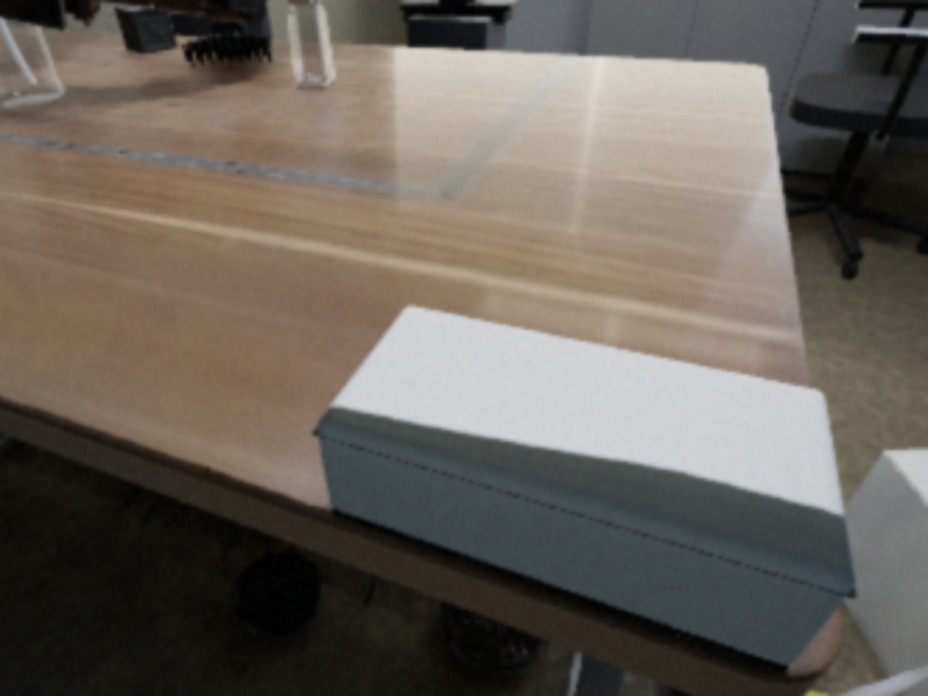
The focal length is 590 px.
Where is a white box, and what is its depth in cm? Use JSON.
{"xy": [487, 451], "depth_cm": 16.6}
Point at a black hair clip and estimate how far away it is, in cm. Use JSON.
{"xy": [219, 46], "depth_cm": 75.6}
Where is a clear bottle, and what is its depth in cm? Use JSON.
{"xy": [15, 51], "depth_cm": 59.8}
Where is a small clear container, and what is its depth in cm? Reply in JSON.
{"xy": [303, 48], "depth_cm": 63.2}
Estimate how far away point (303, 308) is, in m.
0.309
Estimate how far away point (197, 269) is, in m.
0.346
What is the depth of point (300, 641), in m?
1.037
